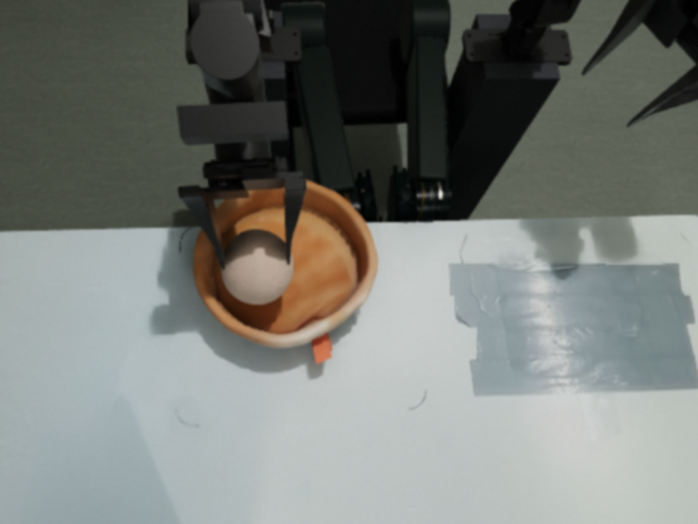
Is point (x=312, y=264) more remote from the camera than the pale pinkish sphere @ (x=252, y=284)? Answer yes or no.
Yes
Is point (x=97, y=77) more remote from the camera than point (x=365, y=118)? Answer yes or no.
Yes
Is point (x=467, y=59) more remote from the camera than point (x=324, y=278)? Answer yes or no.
Yes
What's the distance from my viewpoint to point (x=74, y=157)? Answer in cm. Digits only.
163.0
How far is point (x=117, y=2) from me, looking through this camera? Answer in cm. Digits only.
187.2
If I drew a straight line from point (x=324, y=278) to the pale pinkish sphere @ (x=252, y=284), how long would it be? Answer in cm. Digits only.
13.6
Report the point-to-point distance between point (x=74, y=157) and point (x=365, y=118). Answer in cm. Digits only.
95.1
